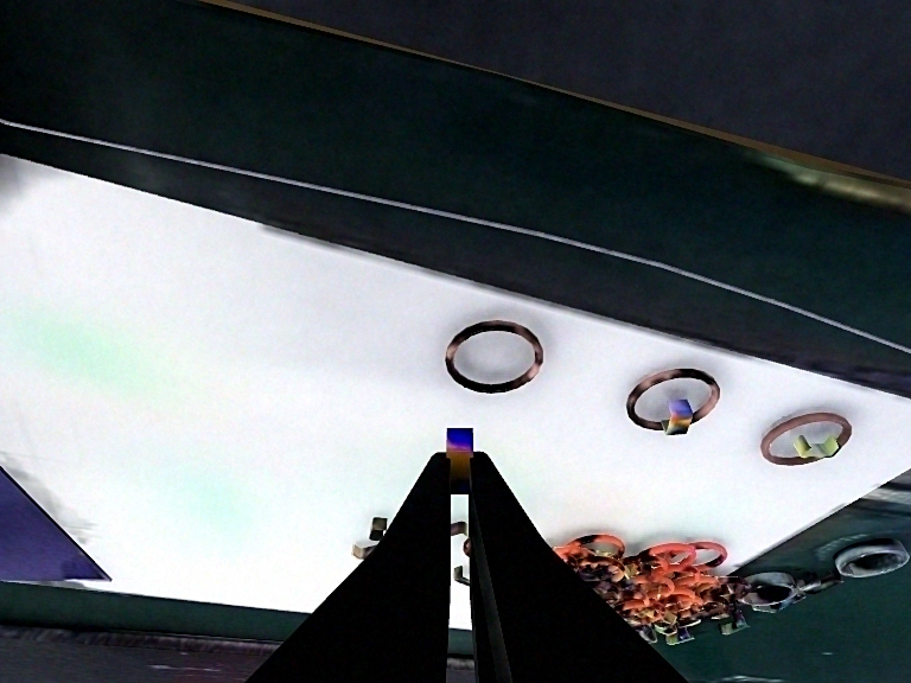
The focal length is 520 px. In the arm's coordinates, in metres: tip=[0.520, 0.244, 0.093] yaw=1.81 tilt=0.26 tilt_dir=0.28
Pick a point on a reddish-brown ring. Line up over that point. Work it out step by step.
Reddish-brown ring: at (797, 421)
Going straight down, the gripper lands at: (457, 343)
Offset right in the image: about 0.095 m
Offset up in the image: about -0.028 m
Image right, in the arm's axes = (cos(yaw), sin(yaw)) = (cos(1.81), sin(1.81)) = (-0.237, 0.972)
Image up, in the arm's axes = (-sin(yaw), cos(yaw)) = (-0.972, -0.237)
Move = offset right * image right + offset up * image up = 0.095 * (-0.237, 0.972) + (-0.028) * (-0.972, -0.237) = (0.005, 0.099) m
New position = tip + move = (0.520, 0.244) + (0.005, 0.099) = (0.525, 0.343) m
Distance to move = sqrt(0.005^2 + 0.099^2) = 0.099 m
Already lined up (within 0.02 m)? 0.099 >= 0.02, so no
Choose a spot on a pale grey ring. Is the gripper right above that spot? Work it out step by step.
Pale grey ring: at (783, 583)
Going straight down, the gripper lands at: (457, 343)
Offset right in the image: about 0.137 m
Offset up in the image: about -0.137 m
Image right, in the arm's axes = (cos(yaw), sin(yaw)) = (cos(1.81), sin(1.81)) = (-0.237, 0.972)
Image up, in the arm's axes = (-sin(yaw), cos(yaw)) = (-0.972, -0.237)
Move = offset right * image right + offset up * image up = 0.137 * (-0.237, 0.972) + (-0.137) * (-0.972, -0.237) = (0.101, 0.166) m
New position = tip + move = (0.520, 0.244) + (0.101, 0.166) = (0.621, 0.410) m
Distance to move = sqrt(0.101^2 + 0.166^2) = 0.194 m
Lined up (within 0.02 m)? 0.194 >= 0.02, so no
